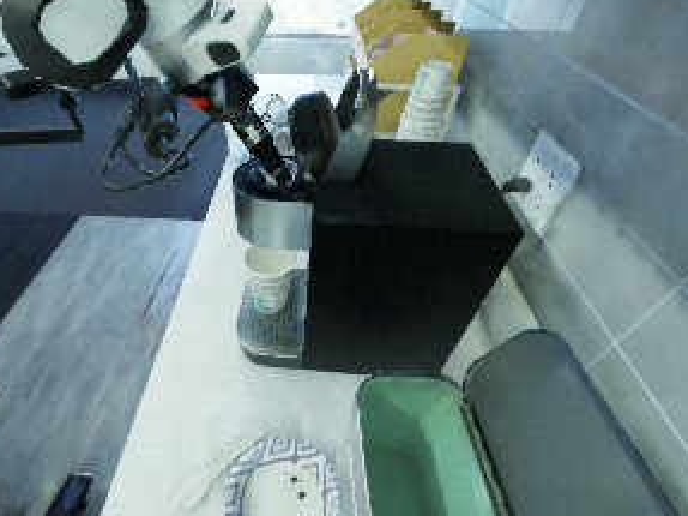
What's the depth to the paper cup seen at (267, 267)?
65.6 cm.
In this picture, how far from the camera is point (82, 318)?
154.3 cm.
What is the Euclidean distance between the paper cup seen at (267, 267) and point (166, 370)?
24.8 cm.
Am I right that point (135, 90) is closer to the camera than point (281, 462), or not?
Yes.
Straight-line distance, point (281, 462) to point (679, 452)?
42.8 cm.
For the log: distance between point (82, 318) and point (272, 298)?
148.8 cm.
